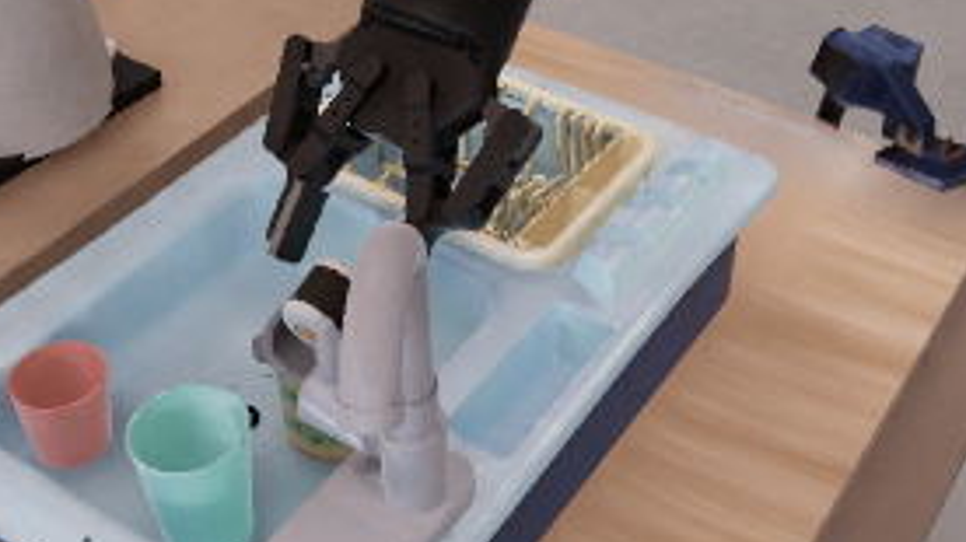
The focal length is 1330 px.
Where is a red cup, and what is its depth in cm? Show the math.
Pixel: (78, 372)
Edge pixels: (55, 343), (63, 468)
Apparent size = sqrt((63 - 55)^2 + (468 - 343)^2) = 125 px
Real size: about 5.7 cm
Distance = focal length * real size / apparent size = 1330 * 5.7 / 125 = 60.6 cm
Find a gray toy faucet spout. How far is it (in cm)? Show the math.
Pixel: (379, 295)
Edge pixels: (386, 220), (386, 433)
Apparent size = 433 - 220 = 213 px
Real size: about 7.2 cm
Distance = focal length * real size / apparent size = 1330 * 7.2 / 213 = 45.0 cm
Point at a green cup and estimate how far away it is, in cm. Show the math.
Pixel: (197, 459)
Edge pixels: (140, 476), (251, 469)
Apparent size = sqrt((251 - 140)^2 + (476 - 469)^2) = 111 px
Real size: about 4.5 cm
Distance = focal length * real size / apparent size = 1330 * 4.5 / 111 = 53.9 cm
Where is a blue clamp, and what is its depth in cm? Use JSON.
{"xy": [859, 78], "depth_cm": 86.3}
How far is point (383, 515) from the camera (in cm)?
52.5
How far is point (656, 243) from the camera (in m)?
0.67
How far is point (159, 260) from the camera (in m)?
0.68
